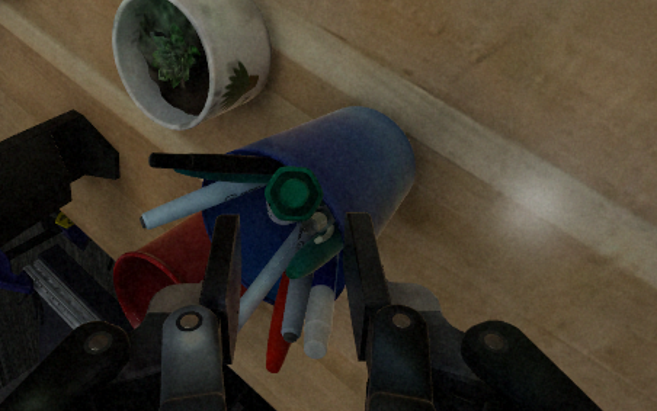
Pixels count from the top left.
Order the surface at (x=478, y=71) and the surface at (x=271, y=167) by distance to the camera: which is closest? The surface at (x=271, y=167).
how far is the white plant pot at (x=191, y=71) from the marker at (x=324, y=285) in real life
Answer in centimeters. About 15 centimetres.
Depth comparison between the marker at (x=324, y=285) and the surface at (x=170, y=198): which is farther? The surface at (x=170, y=198).
